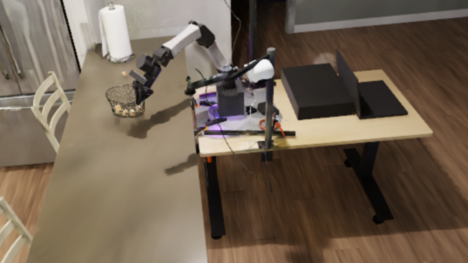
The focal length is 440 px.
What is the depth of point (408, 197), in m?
2.911
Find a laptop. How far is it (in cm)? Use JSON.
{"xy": [374, 100], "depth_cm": 246.4}
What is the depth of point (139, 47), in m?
2.882
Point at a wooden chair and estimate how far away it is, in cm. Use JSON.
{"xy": [2, 206], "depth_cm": 179.5}
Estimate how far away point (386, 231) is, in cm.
270.7
